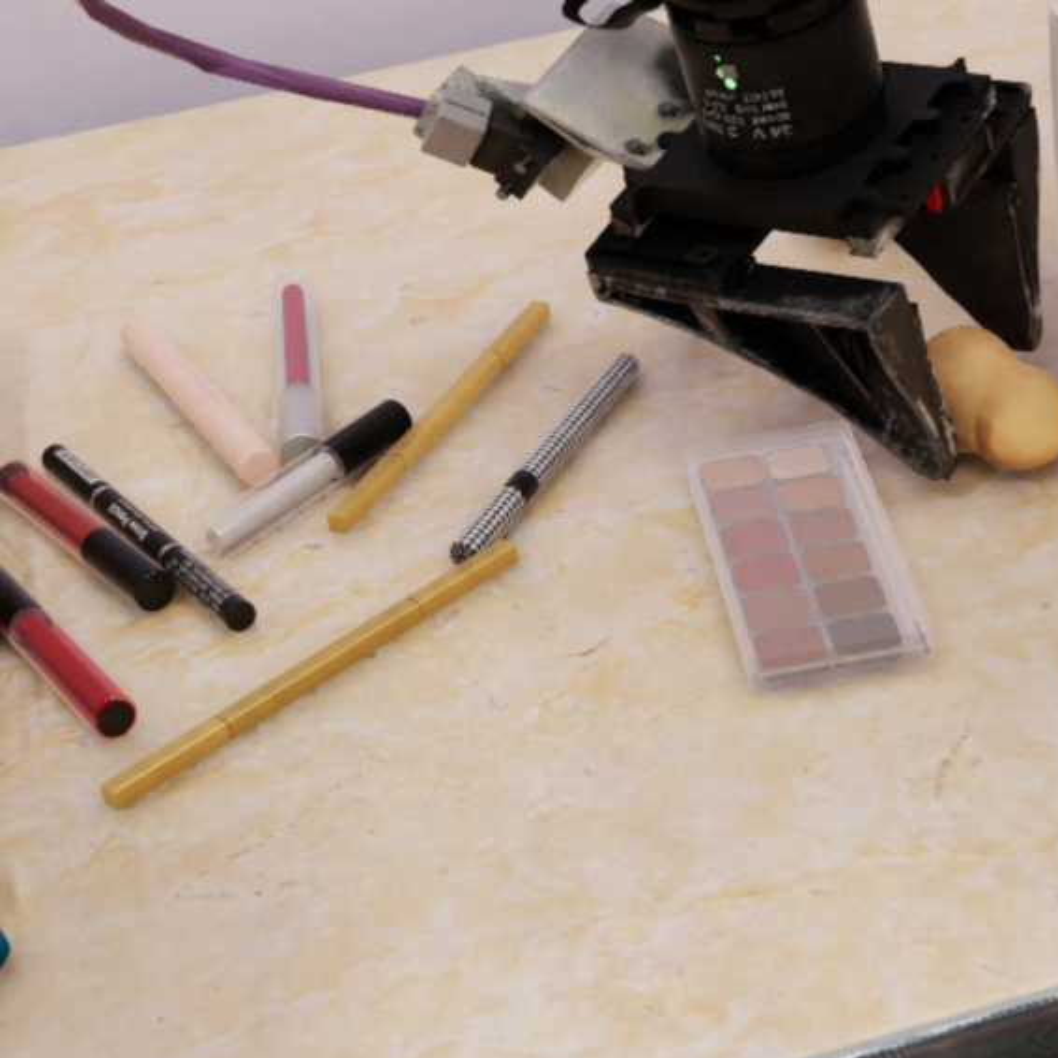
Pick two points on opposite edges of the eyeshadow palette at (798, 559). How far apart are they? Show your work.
Actual size ≈ 5.5 cm
Opposite edges: (719, 583), (893, 531)
Size in pixels = √((893 - 719)² + (583 - 531)²) = 182 px
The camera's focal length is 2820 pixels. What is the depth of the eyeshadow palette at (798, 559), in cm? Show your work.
Depth = focal length × actual size / size in pixels = 2820 × 5.5 / 182 = 85.2 cm
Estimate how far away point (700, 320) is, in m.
0.85
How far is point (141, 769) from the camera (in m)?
0.78
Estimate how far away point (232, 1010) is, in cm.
69.4
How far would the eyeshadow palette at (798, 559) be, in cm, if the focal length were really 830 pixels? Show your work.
Depth = focal length × actual size / size in pixels = 830 × 5.5 / 182 = 25.1 cm
